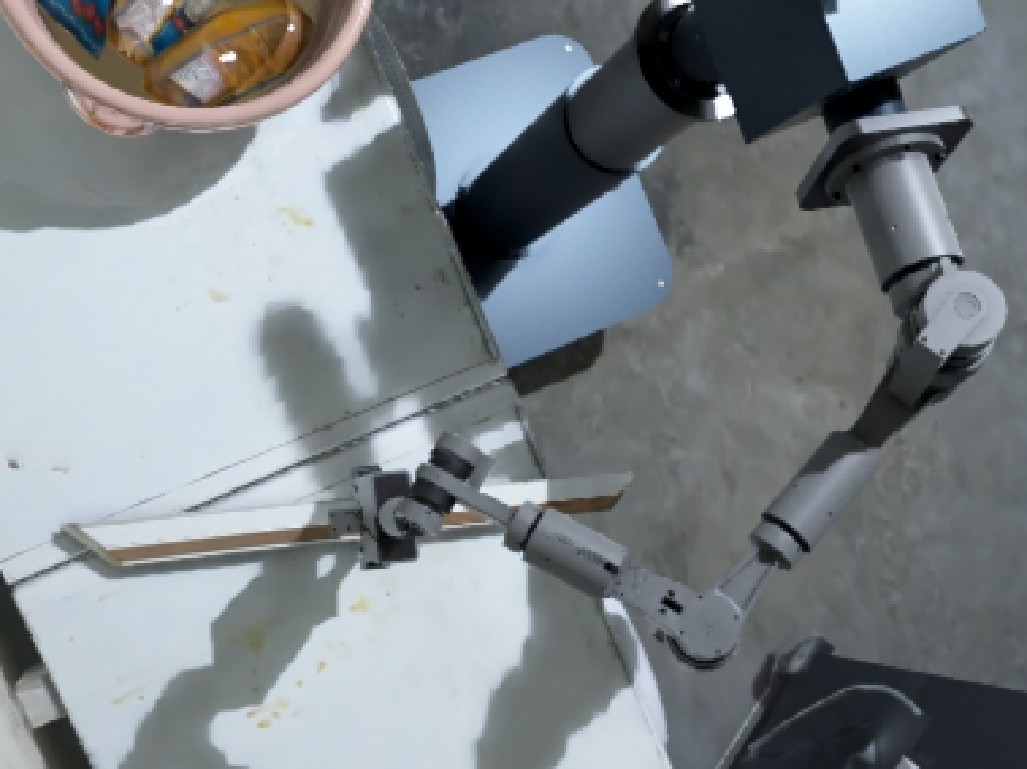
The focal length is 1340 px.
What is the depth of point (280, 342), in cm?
159.1
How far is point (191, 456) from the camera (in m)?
1.56
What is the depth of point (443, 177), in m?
2.37
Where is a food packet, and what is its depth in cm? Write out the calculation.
Location: (280, 31)
Edges: (152, 93), (308, 15)
Size in pixels = √((308 - 152)² + (93 - 15)²) = 174 px
Real size ≈ 20.1 cm
Distance from the camera = focal length × real size / size in pixels = 1340 × 20.1 / 174 = 154.8 cm
